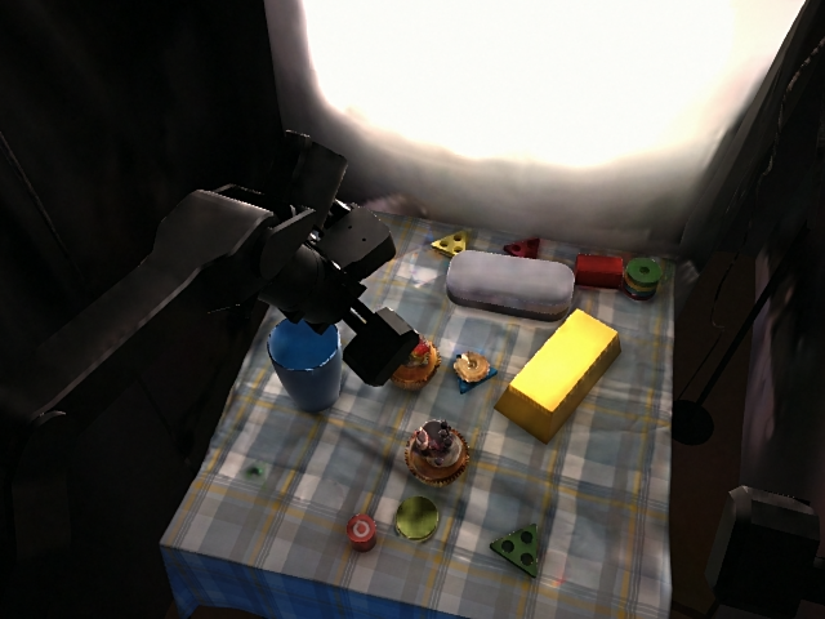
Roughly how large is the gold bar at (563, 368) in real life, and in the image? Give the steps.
Physical size ≈ 15.8 cm
Edges: (519, 425), (601, 322)
Apparent size = √((601 - 519)² + (425 - 322)²) = 132 px
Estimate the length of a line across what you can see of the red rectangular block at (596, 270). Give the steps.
Physical size ≈ 6.1 cm
Edges: (573, 269), (622, 273)
Apparent size = √((622 - 573)² + (273 - 269)²) = 49 px
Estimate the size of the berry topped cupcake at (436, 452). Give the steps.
Physical size ≈ 6.7 cm
Edges: (414, 475), (457, 432)
Apparent size = √((457 - 414)² + (475 - 432)²) = 61 px
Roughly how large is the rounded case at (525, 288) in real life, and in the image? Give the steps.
Physical size ≈ 15.7 cm
Edges: (447, 277), (572, 295)
Apparent size = √((572 - 447)² + (295 - 277)²) = 126 px
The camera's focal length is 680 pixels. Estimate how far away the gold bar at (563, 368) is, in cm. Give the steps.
Depth = focal length × physical size / apparent size = 680 × 15.8 / 132 = 81.4 cm
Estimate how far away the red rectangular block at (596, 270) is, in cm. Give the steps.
Depth = focal length × physical size / apparent size = 680 × 6.1 / 49 = 84.7 cm
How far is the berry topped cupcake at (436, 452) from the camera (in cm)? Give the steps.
Depth = focal length × physical size / apparent size = 680 × 6.7 / 61 = 74.7 cm
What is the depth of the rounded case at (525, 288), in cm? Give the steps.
Depth = focal length × physical size / apparent size = 680 × 15.7 / 126 = 84.7 cm
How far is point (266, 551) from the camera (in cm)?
68.5
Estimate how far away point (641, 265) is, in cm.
87.6
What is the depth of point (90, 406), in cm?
37.1
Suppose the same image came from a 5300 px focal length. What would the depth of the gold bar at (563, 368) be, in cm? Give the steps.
Depth = focal length × physical size / apparent size = 5300 × 15.8 / 132 = 634.4 cm
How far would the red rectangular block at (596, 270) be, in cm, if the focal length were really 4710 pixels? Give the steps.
Depth = focal length × physical size / apparent size = 4710 × 6.1 / 49 = 586.3 cm
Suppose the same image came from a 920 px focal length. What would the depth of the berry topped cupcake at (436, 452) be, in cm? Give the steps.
Depth = focal length × physical size / apparent size = 920 × 6.7 / 61 = 101.0 cm
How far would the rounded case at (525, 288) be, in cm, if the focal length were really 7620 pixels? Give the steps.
Depth = focal length × physical size / apparent size = 7620 × 15.7 / 126 = 949.5 cm
